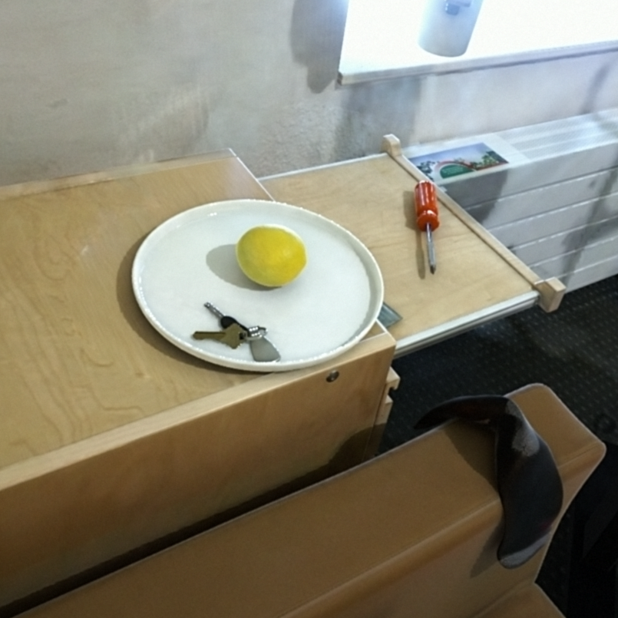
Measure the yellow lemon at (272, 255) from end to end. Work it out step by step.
Physical size ≈ 7.1 cm
Endpoints: (247, 231), (295, 278)
Size in pixels = √((295 − 247)² + (278 − 231)²) = 67 px
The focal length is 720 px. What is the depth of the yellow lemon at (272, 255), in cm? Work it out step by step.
Depth = focal length × physical size / size in pixels = 720 × 7.1 / 67 = 76.3 cm
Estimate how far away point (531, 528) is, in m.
0.707
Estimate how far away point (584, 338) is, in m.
1.936
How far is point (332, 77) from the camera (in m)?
1.138
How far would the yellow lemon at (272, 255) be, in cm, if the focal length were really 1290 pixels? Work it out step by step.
Depth = focal length × physical size / size in pixels = 1290 × 7.1 / 67 = 136.7 cm
